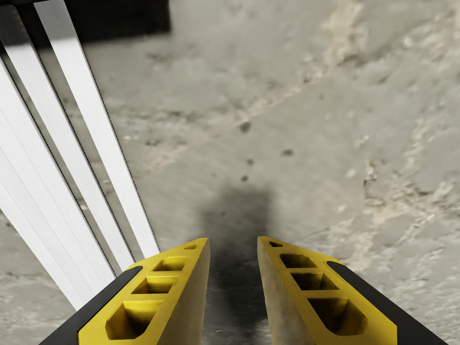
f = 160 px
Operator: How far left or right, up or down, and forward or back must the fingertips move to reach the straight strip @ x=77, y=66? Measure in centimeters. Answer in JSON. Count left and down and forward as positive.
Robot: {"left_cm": 8.4, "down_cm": -9.3, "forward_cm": 3.1}
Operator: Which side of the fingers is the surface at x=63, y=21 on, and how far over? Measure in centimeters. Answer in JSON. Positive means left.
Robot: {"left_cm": 8.5}
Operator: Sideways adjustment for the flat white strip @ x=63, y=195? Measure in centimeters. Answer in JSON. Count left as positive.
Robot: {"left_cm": 12.2}
